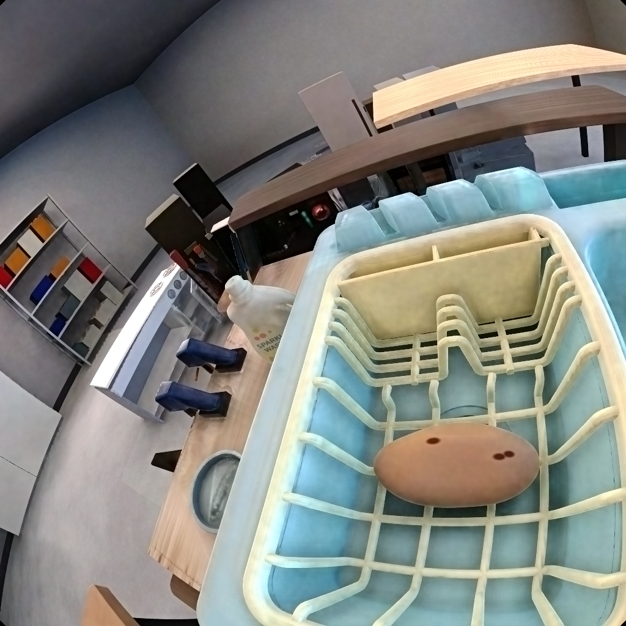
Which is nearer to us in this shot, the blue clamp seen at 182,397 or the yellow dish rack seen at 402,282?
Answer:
yellow dish rack
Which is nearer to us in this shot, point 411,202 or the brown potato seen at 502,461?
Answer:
brown potato seen at 502,461
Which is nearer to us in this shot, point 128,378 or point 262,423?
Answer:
point 262,423
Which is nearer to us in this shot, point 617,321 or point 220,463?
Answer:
point 617,321
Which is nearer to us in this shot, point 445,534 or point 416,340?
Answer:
point 445,534
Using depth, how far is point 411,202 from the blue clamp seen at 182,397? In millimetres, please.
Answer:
248
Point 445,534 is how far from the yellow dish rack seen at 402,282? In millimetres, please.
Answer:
126
